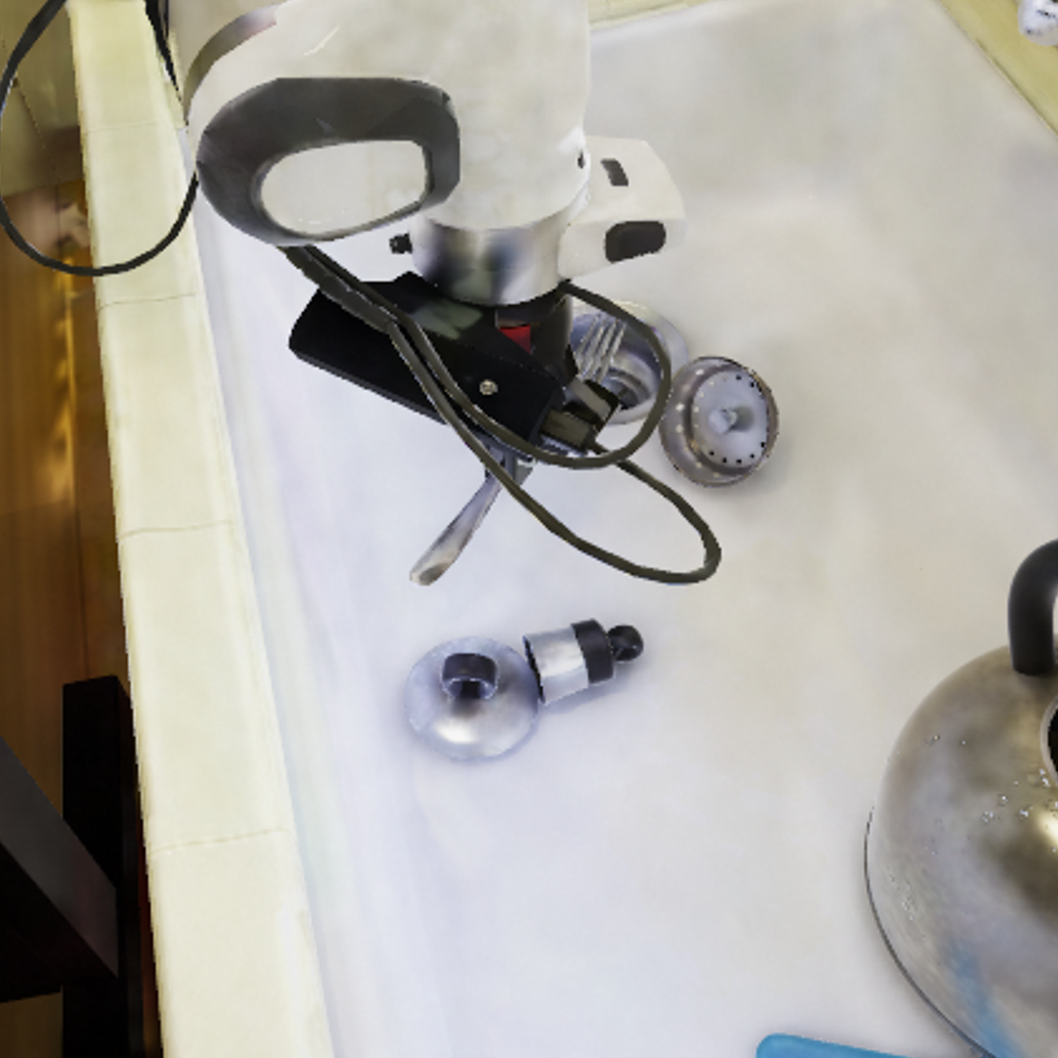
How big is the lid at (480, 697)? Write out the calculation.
Actual size ≈ 7.5 cm
Opposite edges: (404, 697), (539, 697)
Size in pixels = 539 − 404 = 135 px
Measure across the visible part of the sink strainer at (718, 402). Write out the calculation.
Actual size ≈ 7.9 cm
Opposite edges: (718, 357), (718, 487)
Size in pixels = 487 − 357 = 130 px
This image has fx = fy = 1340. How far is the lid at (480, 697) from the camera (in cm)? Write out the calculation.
Depth = focal length × actual size ÷ size in pixels = 1340 × 7.5 ÷ 135 = 74.4 cm
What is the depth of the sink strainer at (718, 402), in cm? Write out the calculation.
Depth = focal length × actual size ÷ size in pixels = 1340 × 7.9 ÷ 130 = 81.4 cm
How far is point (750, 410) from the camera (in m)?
0.812
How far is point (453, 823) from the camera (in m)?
0.713
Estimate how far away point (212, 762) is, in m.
0.555
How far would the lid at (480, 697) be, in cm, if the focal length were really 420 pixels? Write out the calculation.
Depth = focal length × actual size ÷ size in pixels = 420 × 7.5 ÷ 135 = 23.3 cm
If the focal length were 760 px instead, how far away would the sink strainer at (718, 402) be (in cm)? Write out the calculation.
Depth = focal length × actual size ÷ size in pixels = 760 × 7.9 ÷ 130 = 46.2 cm
